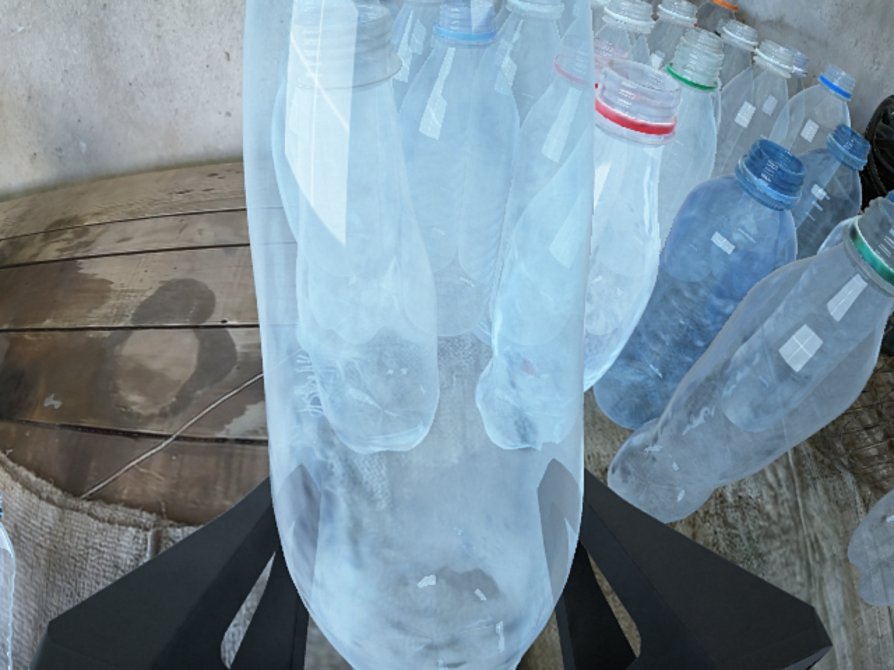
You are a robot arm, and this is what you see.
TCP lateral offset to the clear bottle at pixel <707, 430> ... right by 0.113 m
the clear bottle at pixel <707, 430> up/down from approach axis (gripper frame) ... down by 0.034 m
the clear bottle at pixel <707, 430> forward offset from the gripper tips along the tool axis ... 0.041 m
